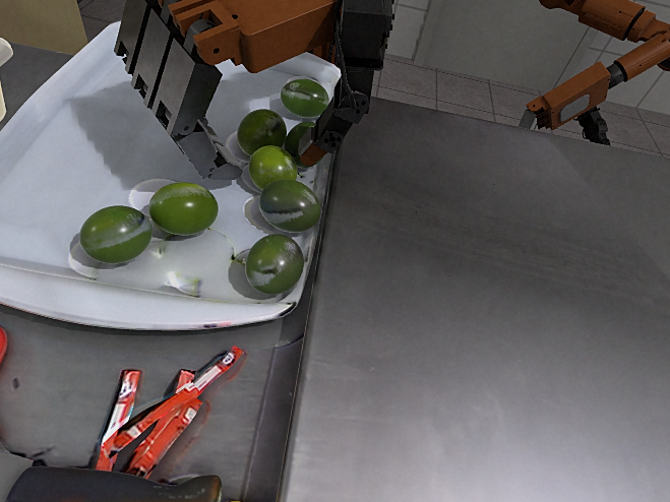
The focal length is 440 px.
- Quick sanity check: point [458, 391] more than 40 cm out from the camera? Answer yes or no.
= No.
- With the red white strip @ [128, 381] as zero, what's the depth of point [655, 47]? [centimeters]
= 49.2
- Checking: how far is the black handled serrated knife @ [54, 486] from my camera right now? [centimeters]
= 27.0
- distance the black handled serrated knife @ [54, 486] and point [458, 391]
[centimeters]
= 25.9
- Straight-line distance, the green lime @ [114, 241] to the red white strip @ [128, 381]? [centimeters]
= 10.8
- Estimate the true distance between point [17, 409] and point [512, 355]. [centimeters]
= 35.4
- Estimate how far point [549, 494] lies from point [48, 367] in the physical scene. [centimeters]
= 35.4
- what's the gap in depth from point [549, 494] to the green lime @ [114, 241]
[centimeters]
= 7.1
